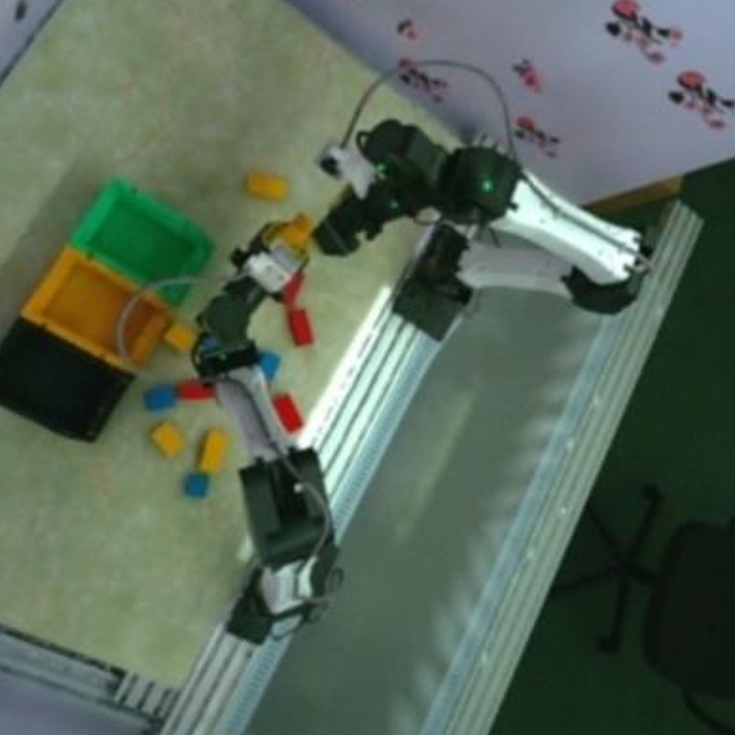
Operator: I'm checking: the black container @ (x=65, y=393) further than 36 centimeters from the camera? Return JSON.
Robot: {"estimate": true}
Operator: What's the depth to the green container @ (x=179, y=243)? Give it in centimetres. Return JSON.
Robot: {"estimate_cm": 94.9}
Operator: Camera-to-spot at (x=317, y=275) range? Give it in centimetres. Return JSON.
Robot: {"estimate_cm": 103.9}
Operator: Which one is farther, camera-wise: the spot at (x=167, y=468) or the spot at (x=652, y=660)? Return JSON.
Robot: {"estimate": "spot at (x=652, y=660)"}
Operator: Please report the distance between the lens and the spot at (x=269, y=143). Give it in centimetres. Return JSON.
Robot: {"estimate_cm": 99.7}
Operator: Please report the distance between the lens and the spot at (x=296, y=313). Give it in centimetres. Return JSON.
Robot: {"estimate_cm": 100.4}
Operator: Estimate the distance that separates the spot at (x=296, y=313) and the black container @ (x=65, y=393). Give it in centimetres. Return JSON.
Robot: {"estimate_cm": 38.4}
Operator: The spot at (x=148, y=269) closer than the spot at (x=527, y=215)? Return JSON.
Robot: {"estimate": false}
